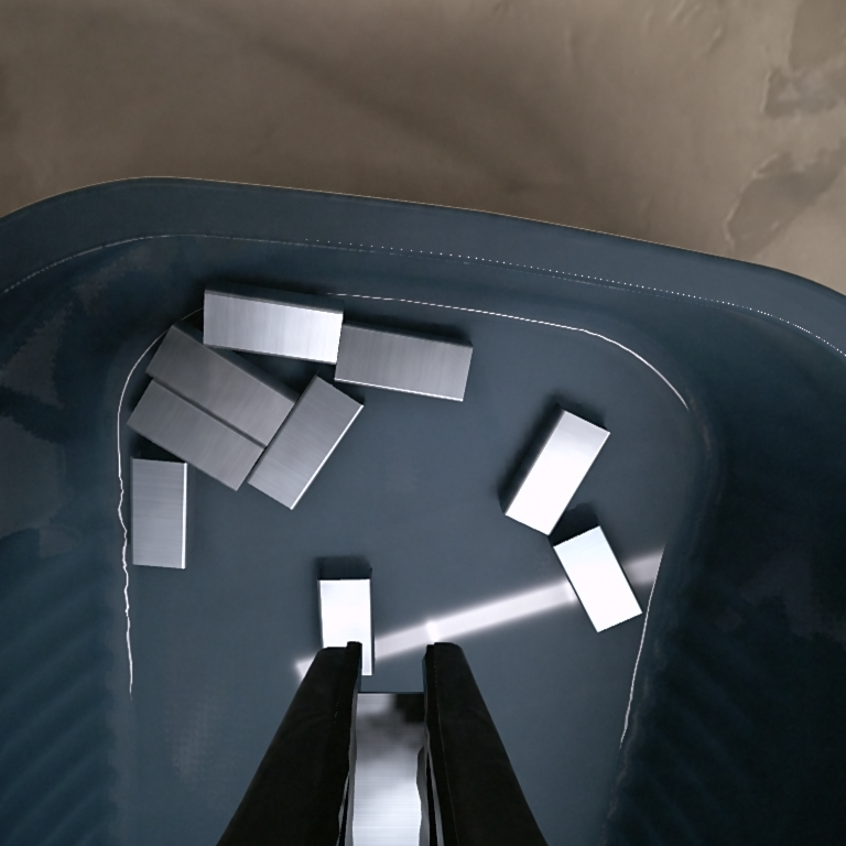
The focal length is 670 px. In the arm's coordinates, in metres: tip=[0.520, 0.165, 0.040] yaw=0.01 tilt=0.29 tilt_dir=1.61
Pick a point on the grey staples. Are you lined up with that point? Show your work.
Grey staples: at (247, 331)
Spot straight below the gripper: (396, 500)
Gap right in the picture ≈ -0.033 m
Gap up in the picture ≈ 0.041 m
Picture right, in the arm's axes = (cos(yaw), sin(yaw)) = (cos(0.01), sin(0.01)) = (1.000, 0.010)
Picture up, in the arm's axes = (-sin(yaw), cos(yaw)) = (-0.010, 1.000)
Move = gap right * picture right + gap up * picture up = -0.033 * (1.000, 0.010) + 0.041 * (-0.010, 1.000) = (-0.033, 0.041) m
New position = tip + move = (0.520, 0.165) + (-0.033, 0.041) = (0.487, 0.206) m
Distance to move = sqrt((-0.033)^2 + 0.041^2) = 0.053 m
Lined up (within 0.02 m)? 0.053 >= 0.02, so no
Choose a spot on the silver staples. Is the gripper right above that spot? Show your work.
Silver staples: at (219, 380)
Spot straight below the gripper: (396, 500)
Gap right in the picture ≈ -0.039 m
Gap up in the picture ≈ 0.030 m
Picture right, in the arm's axes = (cos(yaw), sin(yaw)) = (cos(0.01), sin(0.01)) = (1.000, 0.010)
Picture up, in the arm's axes = (-sin(yaw), cos(yaw)) = (-0.010, 1.000)
Move = gap right * picture right + gap up * picture up = -0.039 * (1.000, 0.010) + 0.030 * (-0.010, 1.000) = (-0.039, 0.030) m
New position = tip + move = (0.520, 0.165) + (-0.039, 0.030) = (0.481, 0.195) m
Distance to move = sqrt((-0.039)^2 + 0.030^2) = 0.049 m
Lined up (within 0.02 m)? 0.049 >= 0.02, so no
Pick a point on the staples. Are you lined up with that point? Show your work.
Staples: at (541, 477)
Spot straight below the gripper: (396, 500)
Gap right in the picture ≈ 0.032 m
Gap up in the picture ≈ 0.010 m
Picture right, in the arm's axes = (cos(yaw), sin(yaw)) = (cos(0.01), sin(0.01)) = (1.000, 0.010)
Picture up, in the arm's axes = (-sin(yaw), cos(yaw)) = (-0.010, 1.000)
Move = gap right * picture right + gap up * picture up = 0.032 * (1.000, 0.010) + 0.010 * (-0.010, 1.000) = (0.032, 0.010) m
New position = tip + move = (0.520, 0.165) + (0.032, 0.010) = (0.552, 0.175) m
Distance to move = sqrt(0.032^2 + 0.010^2) = 0.034 m
Lined up (within 0.02 m)? 0.034 >= 0.02, so no
